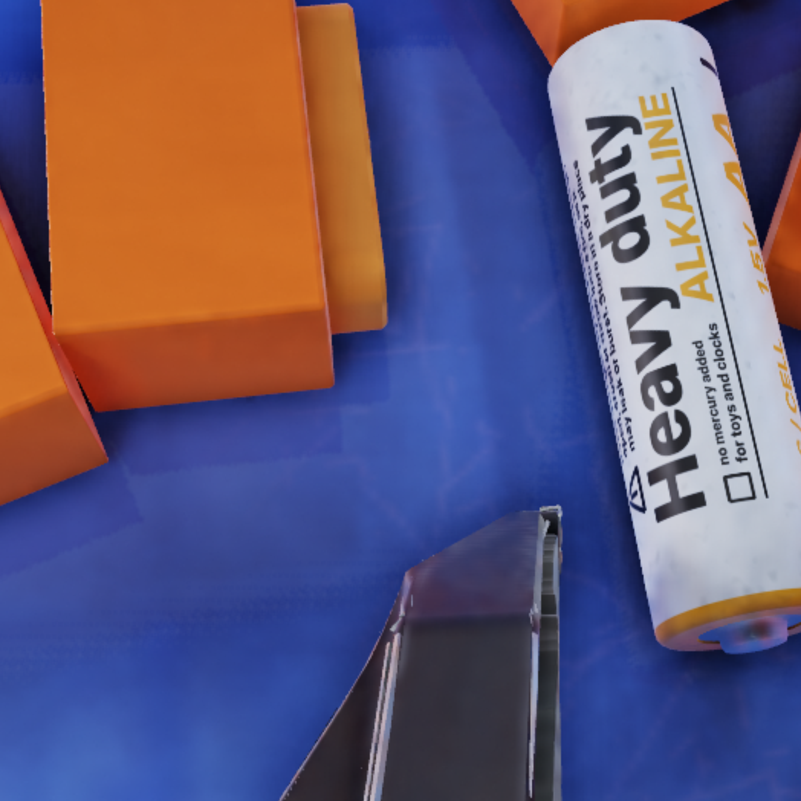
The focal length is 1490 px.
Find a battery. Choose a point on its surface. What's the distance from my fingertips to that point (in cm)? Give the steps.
Where the fingertips would meet: at (712, 539), depth ≈ 10.6 cm
Battery: at (749, 448), depth ≈ 10.7 cm
Ahead = object depth − fingertip depth = 10.7 − 10.6 = 0.1 cm
Right of the fingertips ≈ 0.3 cm
Down from the fingertips ≈ -0.6 cm
Total distance = √(ahead² + right² + down²) = √(0.1² + 0.3² + (-0.6)²) = 0.7 cm
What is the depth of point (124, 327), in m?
0.105
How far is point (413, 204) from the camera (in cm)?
12.8
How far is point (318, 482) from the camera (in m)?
0.119
